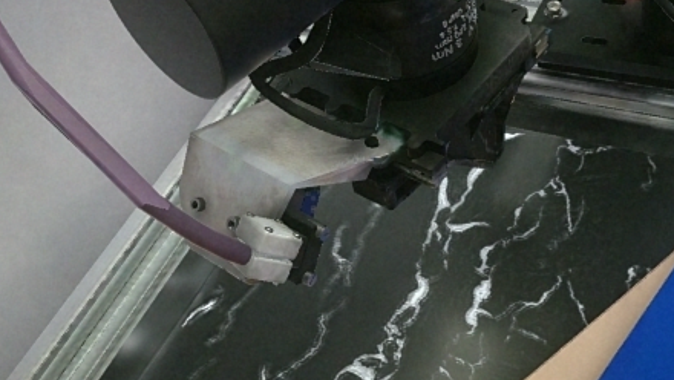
**Question:** Along the viewing direction, how far away is the spot at (204, 219)? Measure in inches.
**Answer:** 14.1 inches

**Question:** what depth is the spot at (601, 172) at
Measure in inches.
**Answer:** 21.9 inches

**Question:** Quick one: depth of the spot at (628, 247)? Measure in inches.
**Answer:** 20.4 inches

**Question:** The spot at (595, 42) or the spot at (368, 54): which one is farther away from the camera?
**Answer:** the spot at (595, 42)

